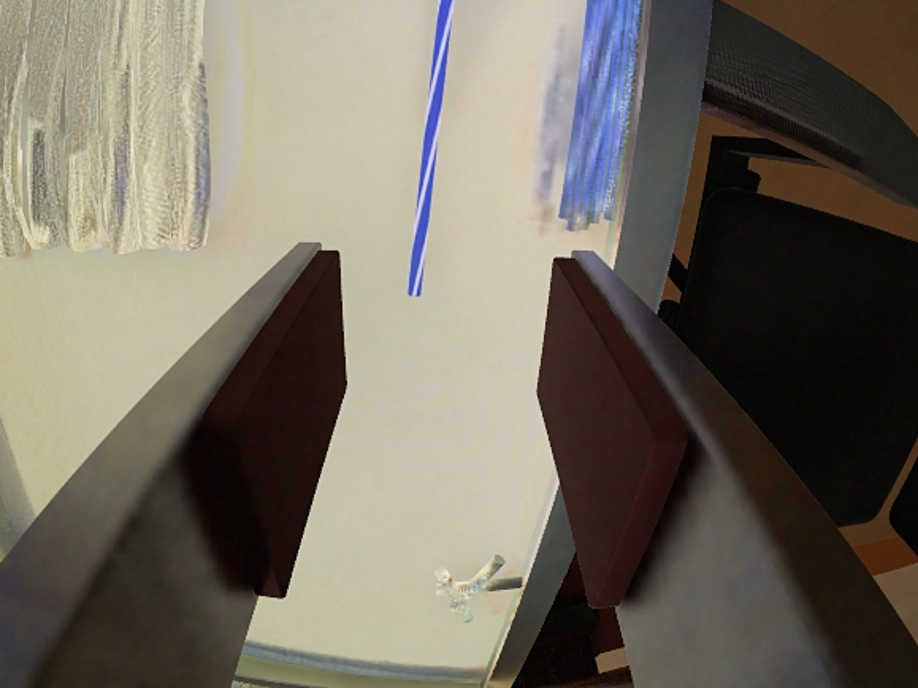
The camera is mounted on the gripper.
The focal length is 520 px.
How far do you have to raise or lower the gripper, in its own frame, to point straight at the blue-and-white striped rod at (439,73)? 38 mm up
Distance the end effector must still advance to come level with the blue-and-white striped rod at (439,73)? 40 mm
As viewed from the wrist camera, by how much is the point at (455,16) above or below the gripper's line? 51 mm up
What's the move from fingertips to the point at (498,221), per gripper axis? 12 mm to the right, 6 mm up, 41 mm forward
